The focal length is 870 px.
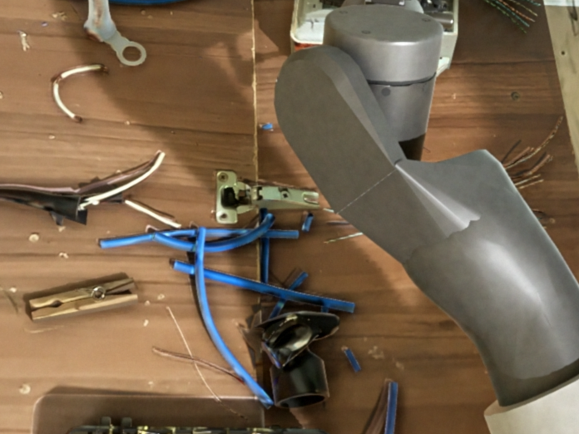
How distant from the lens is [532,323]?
41.0 centimetres

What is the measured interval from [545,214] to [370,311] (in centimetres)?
15.4

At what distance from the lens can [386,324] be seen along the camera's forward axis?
24.80 inches

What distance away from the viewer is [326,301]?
62.9 centimetres

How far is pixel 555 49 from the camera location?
6.087 feet

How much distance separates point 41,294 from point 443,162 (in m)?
0.318

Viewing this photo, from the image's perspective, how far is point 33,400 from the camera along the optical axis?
573 millimetres

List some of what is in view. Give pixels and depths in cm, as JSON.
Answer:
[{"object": "black taped cable", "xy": [42, 202], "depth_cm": 61.6}, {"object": "straight blue tube", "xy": [287, 293], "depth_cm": 62.8}, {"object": "cabinet hinge", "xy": [271, 194], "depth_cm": 65.5}, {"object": "black plastic fitting", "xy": [281, 346], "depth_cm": 59.5}]

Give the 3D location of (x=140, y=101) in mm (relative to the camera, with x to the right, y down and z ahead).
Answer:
(-116, -90, 674)

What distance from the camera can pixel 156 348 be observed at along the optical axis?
597 millimetres

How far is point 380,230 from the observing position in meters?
0.429

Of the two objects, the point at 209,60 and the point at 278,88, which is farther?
the point at 209,60

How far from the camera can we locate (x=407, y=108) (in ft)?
1.428

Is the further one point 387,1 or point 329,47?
point 387,1

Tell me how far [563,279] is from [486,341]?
47mm

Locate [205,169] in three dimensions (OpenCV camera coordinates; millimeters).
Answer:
(-64, -36, 662)

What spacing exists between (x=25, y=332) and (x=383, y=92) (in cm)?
30.9
